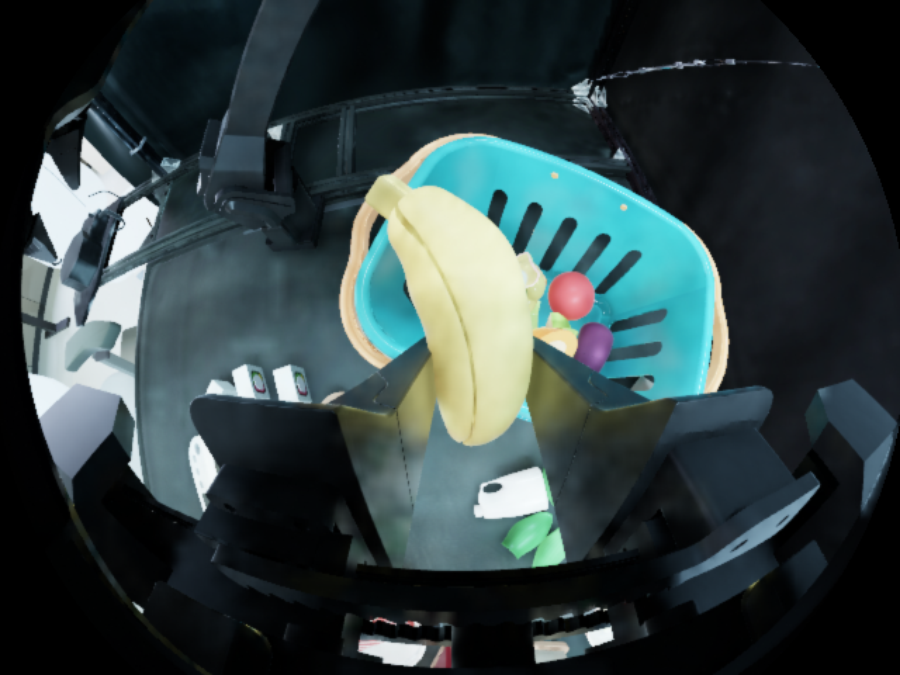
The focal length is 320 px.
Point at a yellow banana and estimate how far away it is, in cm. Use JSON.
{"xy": [460, 258], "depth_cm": 7.1}
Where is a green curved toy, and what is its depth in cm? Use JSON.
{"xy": [528, 536], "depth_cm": 25.4}
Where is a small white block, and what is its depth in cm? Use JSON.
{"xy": [297, 380], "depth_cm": 27.3}
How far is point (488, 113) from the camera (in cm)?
37.8
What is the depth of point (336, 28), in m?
0.261
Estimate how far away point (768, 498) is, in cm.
2.2
